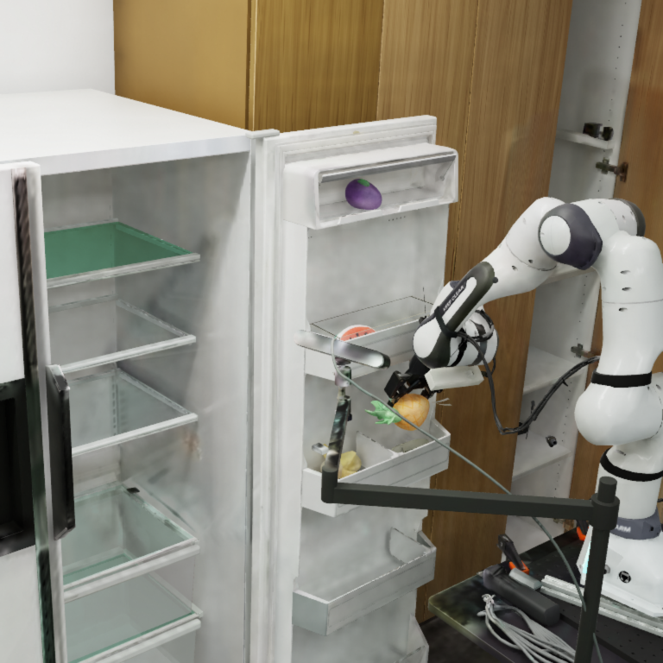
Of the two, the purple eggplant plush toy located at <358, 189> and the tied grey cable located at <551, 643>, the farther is the purple eggplant plush toy.
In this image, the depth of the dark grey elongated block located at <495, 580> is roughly 2.04 m.
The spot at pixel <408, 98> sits 2.69 m from the camera.
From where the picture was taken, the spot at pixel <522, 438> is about 3.84 m away.
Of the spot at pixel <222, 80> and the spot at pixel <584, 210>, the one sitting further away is the spot at pixel <222, 80>.
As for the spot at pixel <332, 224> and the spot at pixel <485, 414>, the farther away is the spot at pixel <485, 414>.
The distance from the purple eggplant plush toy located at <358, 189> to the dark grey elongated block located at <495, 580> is 0.87 m.
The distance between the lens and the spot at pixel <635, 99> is 3.29 m.
